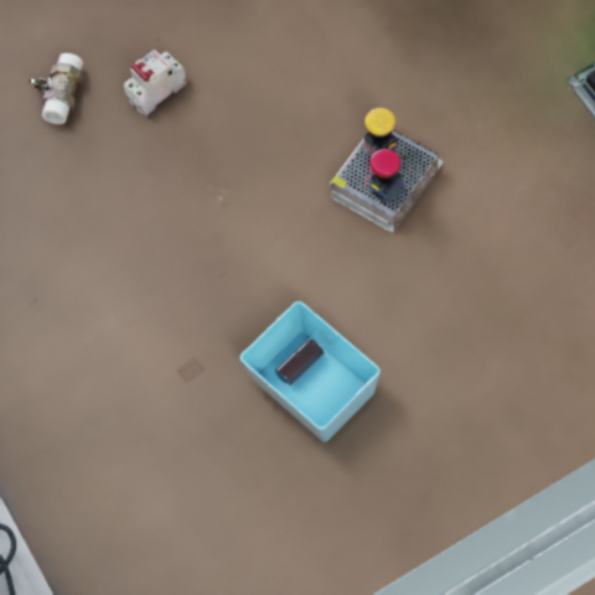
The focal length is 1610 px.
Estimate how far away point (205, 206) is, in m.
2.136
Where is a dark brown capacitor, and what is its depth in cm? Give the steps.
Pixel: (301, 363)
Edges: (281, 380), (318, 343)
Apparent span = sqrt((318 - 281)^2 + (380 - 343)^2) = 52 px
True span ≈ 6.5 cm
Distance = focal length * true span / apparent span = 1610 * 6.5 / 52 = 201.2 cm
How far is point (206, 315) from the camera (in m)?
2.070
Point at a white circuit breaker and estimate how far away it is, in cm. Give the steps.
Pixel: (169, 78)
Edges: (129, 98), (176, 60)
Apparent span = sqrt((176 - 129)^2 + (98 - 60)^2) = 60 px
True span ≈ 8.2 cm
Distance = focal length * true span / apparent span = 1610 * 8.2 / 60 = 220.0 cm
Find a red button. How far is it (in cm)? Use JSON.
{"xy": [389, 184], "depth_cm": 205.7}
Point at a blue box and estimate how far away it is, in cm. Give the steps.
Pixel: (317, 408)
Edges: (266, 330), (357, 410)
Apparent span = sqrt((357 - 266)^2 + (410 - 330)^2) = 121 px
True span ≈ 14.9 cm
Distance = focal length * true span / apparent span = 1610 * 14.9 / 121 = 198.3 cm
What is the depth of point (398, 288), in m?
2.082
